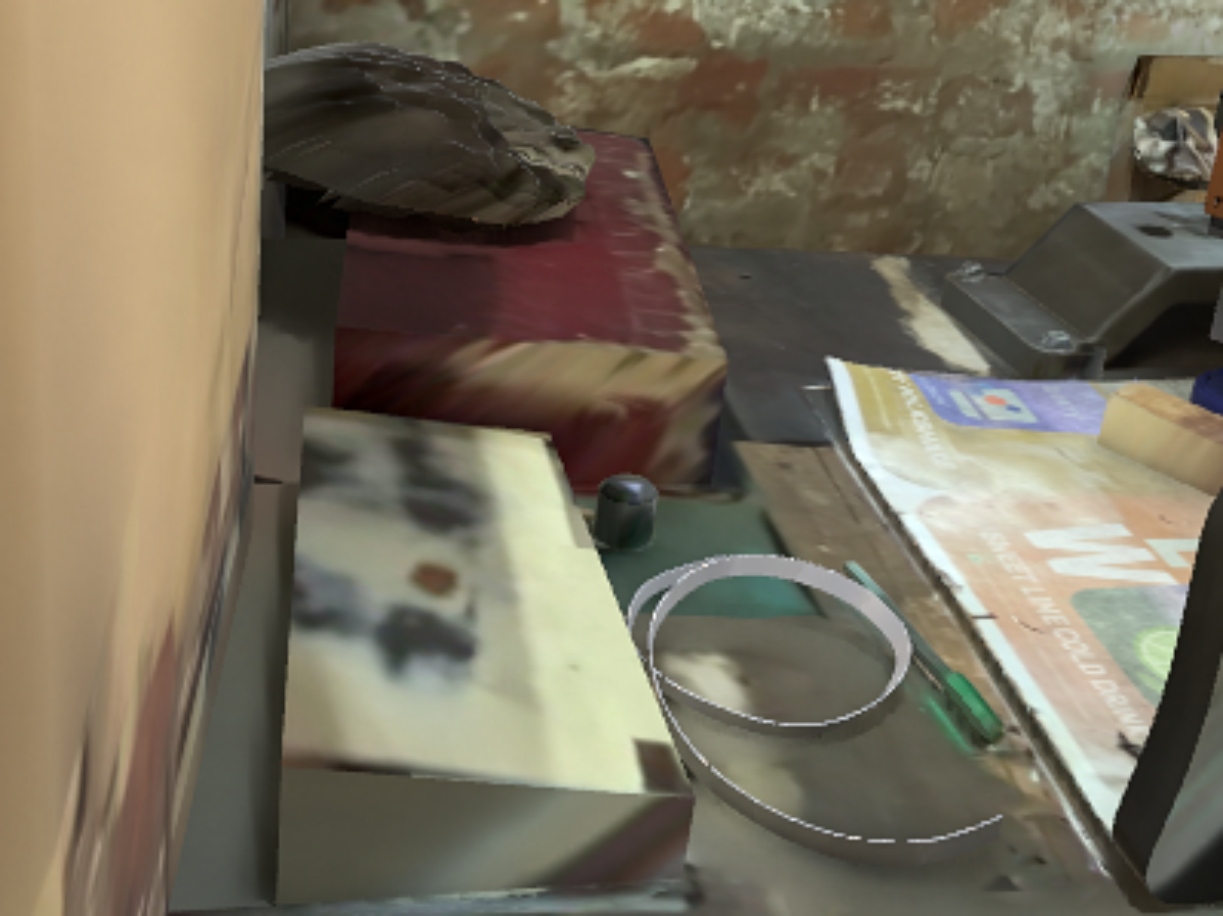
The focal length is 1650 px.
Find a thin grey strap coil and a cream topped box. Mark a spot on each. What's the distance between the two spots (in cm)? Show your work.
Thin grey strap coil: at (930, 853), depth: about 65.9 cm
Cream topped box: at (439, 718), depth: about 64.8 cm
Gap across the image: about 20.4 cm
Depth gap = 65.9 - 64.8 = 1.1 cm
Straight-line distance = sqrt(gap across the image^2 + depth gap^2) = sqrt(20.4^2 + 1.1^2) = 20.4 cm
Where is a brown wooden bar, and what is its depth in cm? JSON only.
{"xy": [1144, 433], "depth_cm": 100.5}
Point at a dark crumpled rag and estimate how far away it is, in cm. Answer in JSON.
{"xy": [381, 148], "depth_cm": 98.4}
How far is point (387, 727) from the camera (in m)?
0.635
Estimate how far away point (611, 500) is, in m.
0.872
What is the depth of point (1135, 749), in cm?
74.4
